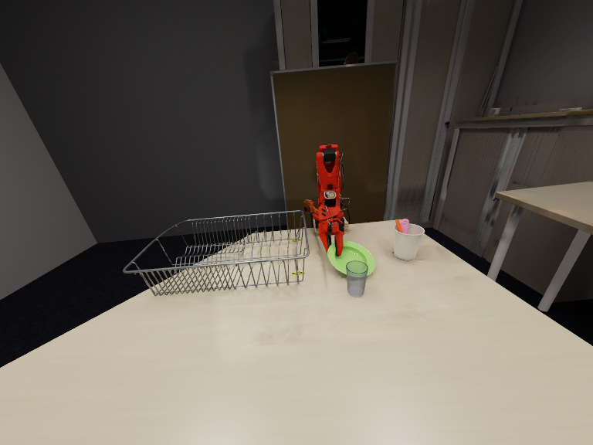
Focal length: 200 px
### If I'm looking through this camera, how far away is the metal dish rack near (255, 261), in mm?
437

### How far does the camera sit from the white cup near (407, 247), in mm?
530

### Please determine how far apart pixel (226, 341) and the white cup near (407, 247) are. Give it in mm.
472

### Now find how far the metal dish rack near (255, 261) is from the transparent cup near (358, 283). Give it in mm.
224

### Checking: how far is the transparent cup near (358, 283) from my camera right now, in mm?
426

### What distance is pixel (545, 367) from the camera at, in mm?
296

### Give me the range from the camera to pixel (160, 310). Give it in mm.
455

